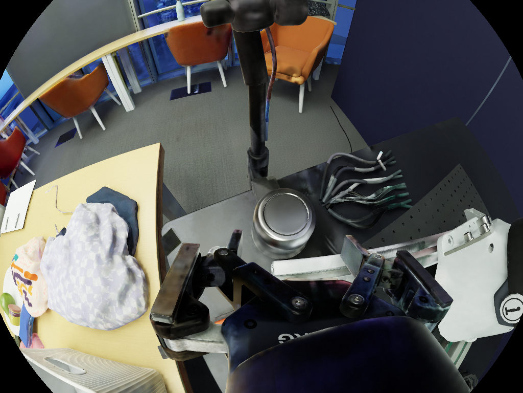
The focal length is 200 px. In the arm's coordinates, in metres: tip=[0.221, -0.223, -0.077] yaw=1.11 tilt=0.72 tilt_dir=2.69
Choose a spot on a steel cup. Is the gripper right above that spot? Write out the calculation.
Steel cup: pixel (284, 216)
Spot straight below the gripper: (289, 242)
Gap right in the image ≈ -0.006 m
Gap up in the image ≈ 0.027 m
Image right, in the arm's axes = (cos(yaw), sin(yaw)) = (cos(1.11), sin(1.11)) = (0.445, 0.896)
Image up, in the arm's axes = (-sin(yaw), cos(yaw)) = (-0.896, 0.445)
Move = gap right * image right + gap up * image up = -0.006 * (0.445, 0.896) + 0.027 * (-0.896, 0.445) = (-0.027, 0.007) m
Goal = tip + move = (0.221, -0.223) + (-0.027, 0.007) = (0.194, -0.216) m
Distance to move = sqrt((-0.027)^2 + 0.007^2) = 0.028 m
Lined up (within 0.02 m)? 0.028 >= 0.02, so no
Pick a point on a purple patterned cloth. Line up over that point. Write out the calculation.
Purple patterned cloth: pixel (80, 270)
Spot straight below the gripper: (289, 242)
Gap right in the image ≈ -0.316 m
Gap up in the image ≈ -0.076 m
Image right, in the arm's axes = (cos(yaw), sin(yaw)) = (cos(1.11), sin(1.11)) = (0.445, 0.896)
Image up, in the arm's axes = (-sin(yaw), cos(yaw)) = (-0.896, 0.445)
Move = gap right * image right + gap up * image up = -0.316 * (0.445, 0.896) + (-0.076) * (-0.896, 0.445) = (-0.073, -0.317) m
Goal = tip + move = (0.221, -0.223) + (-0.073, -0.317) = (0.148, -0.540) m
Distance to move = sqrt((-0.073)^2 + (-0.317)^2) = 0.325 m
Lined up before moving (within 0.02 m)? 0.325 >= 0.02, so no
